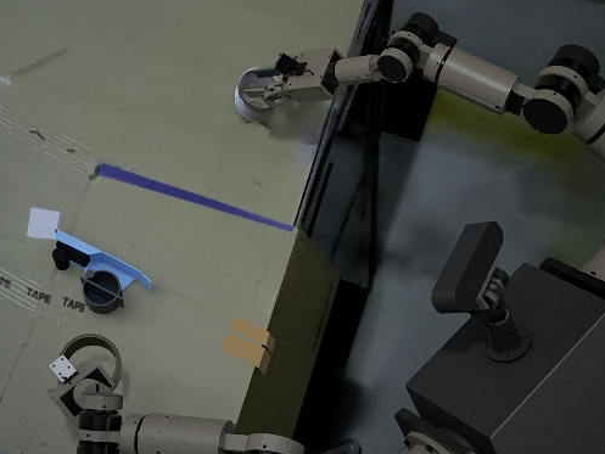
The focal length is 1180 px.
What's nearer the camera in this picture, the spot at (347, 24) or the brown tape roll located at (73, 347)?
The brown tape roll located at (73, 347).

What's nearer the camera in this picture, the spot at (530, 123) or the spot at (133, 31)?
The spot at (530, 123).

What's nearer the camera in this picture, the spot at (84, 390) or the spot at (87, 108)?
The spot at (84, 390).

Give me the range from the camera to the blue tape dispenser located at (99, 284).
2.07m.

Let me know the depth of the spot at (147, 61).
2.26m.

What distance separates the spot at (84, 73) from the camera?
2.24m.

